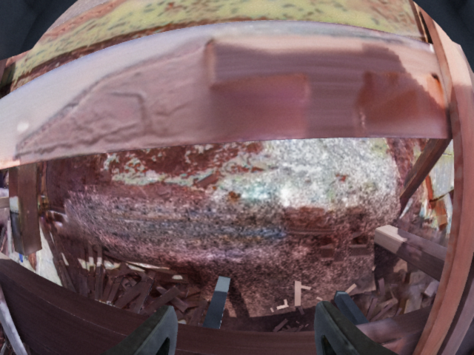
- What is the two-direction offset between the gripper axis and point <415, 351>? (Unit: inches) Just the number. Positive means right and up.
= (7.6, -5.5)
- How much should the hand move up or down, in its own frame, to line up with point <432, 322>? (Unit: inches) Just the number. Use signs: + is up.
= -3.7
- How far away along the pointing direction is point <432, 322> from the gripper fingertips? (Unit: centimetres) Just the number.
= 1.7
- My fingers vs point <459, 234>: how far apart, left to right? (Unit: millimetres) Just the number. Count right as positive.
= 193
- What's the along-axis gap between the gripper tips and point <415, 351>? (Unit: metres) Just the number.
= 0.009
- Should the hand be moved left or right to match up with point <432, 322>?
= right
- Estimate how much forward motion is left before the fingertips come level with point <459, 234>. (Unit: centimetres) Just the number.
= 4.2
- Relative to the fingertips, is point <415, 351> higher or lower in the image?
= lower
